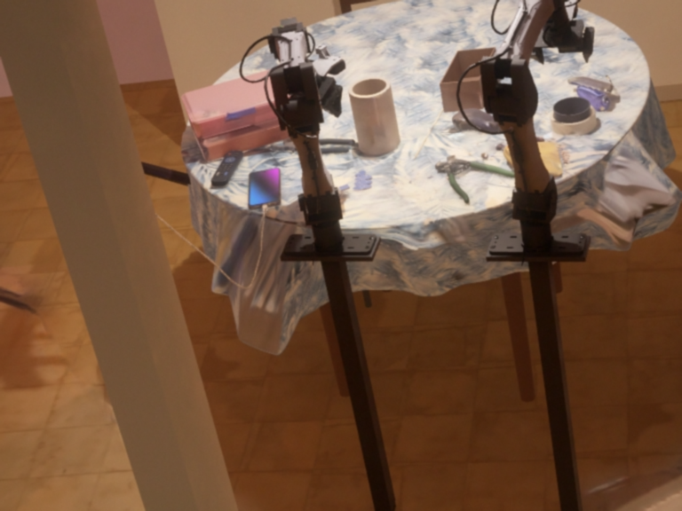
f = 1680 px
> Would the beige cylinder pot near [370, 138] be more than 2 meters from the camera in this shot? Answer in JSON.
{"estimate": true}
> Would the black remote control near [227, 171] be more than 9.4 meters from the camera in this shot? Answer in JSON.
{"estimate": false}
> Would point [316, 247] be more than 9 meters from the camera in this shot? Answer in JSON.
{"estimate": false}
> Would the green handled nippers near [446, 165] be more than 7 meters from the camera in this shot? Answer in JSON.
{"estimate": false}
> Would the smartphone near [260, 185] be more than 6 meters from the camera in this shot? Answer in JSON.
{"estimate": false}
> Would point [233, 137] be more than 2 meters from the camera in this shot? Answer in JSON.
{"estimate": true}
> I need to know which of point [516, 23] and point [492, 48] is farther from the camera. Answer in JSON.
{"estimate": "point [492, 48]"}
